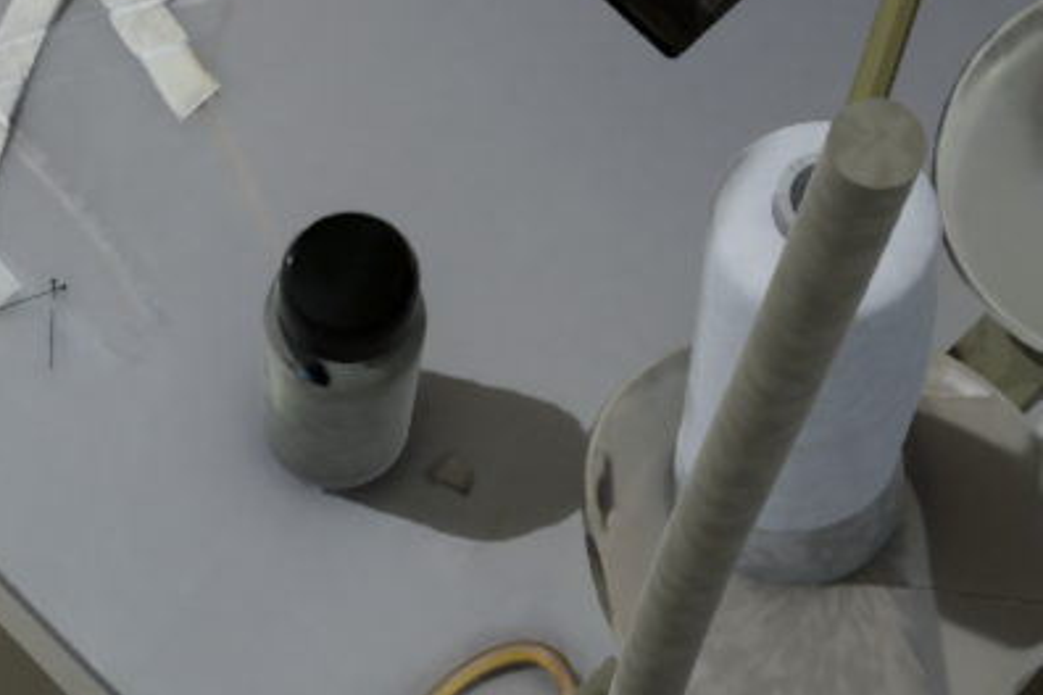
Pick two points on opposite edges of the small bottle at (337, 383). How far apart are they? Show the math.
Actual span ≈ 4.4 cm
Edges: (260, 375), (415, 392)
Apparent span = √((415 - 260)² + (392 - 375)²) = 156 px
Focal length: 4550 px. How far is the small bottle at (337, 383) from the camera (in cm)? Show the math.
Depth = focal length · actual span / apparent span = 4550 · 4.4 / 156 = 128.3 cm
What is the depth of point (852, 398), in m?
1.106
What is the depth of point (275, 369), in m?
1.273
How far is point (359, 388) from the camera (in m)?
1.258
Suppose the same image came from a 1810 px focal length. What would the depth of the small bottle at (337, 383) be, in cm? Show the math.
Depth = focal length · actual span / apparent span = 1810 · 4.4 / 156 = 51.1 cm
